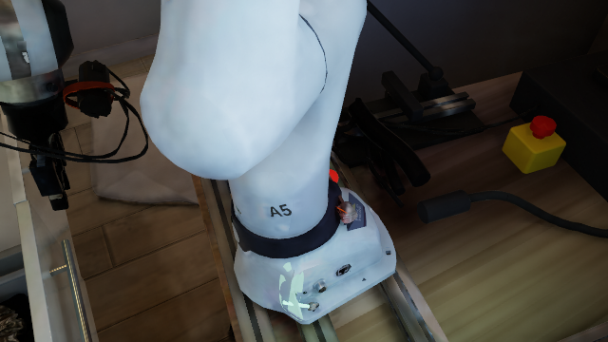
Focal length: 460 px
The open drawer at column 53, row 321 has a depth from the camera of 572 millimetres.
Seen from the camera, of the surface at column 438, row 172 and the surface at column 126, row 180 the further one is the surface at column 126, row 180.
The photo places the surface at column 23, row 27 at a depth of 465 millimetres.
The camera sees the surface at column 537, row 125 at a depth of 772 millimetres.
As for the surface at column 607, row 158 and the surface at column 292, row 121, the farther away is the surface at column 607, row 158.
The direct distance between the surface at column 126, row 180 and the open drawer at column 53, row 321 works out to 1282 millimetres.
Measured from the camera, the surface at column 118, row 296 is 1462 millimetres away.
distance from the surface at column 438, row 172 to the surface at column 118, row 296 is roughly 1122 millimetres
